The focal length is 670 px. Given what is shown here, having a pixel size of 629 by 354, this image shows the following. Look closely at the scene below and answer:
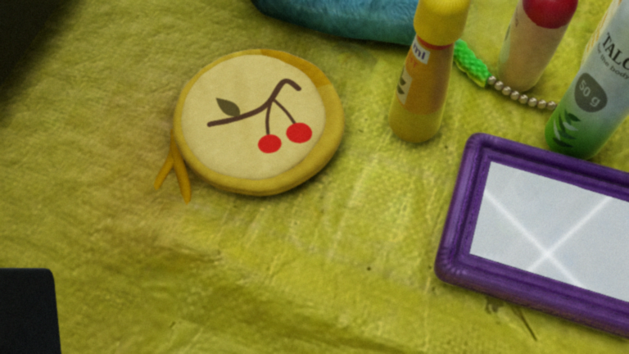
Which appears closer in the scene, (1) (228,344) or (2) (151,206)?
(1) (228,344)

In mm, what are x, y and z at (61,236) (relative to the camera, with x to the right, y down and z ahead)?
(-136, 32, 358)

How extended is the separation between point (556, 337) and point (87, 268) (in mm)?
244

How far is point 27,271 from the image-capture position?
0.252 feet

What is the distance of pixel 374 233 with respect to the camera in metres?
0.367

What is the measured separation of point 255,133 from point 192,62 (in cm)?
7.5

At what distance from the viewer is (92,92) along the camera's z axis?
40.5 centimetres

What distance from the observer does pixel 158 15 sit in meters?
0.430

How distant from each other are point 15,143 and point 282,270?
0.579ft

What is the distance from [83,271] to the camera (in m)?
0.347

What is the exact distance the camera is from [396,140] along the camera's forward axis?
39.2 centimetres

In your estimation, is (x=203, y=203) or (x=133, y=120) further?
(x=133, y=120)

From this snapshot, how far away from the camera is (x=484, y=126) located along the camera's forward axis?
397 mm

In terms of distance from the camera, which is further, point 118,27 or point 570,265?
point 118,27

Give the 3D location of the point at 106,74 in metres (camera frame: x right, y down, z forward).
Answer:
(-0.127, -0.063, 0.410)

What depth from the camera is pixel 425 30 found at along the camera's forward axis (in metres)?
0.306

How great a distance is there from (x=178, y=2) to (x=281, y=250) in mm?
186
